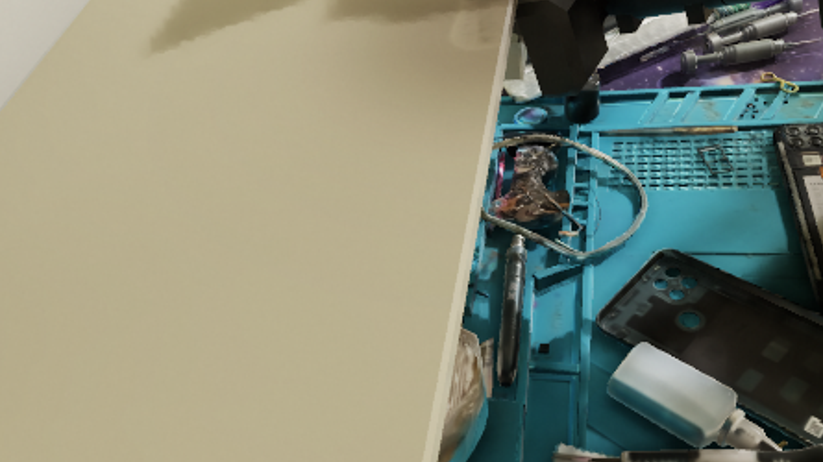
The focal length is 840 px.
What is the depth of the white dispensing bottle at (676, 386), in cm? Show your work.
Physical span ≈ 3.7 cm
Endpoints: (655, 423), (689, 366)
Span in the image = √((689 − 655)² + (423 − 366)²) = 66 px
Depth = focal length × physical span / span in the image = 840 × 3.7 / 66 = 47.1 cm
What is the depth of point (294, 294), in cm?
31.9
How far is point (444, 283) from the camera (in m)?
0.305
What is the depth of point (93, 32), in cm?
51.6
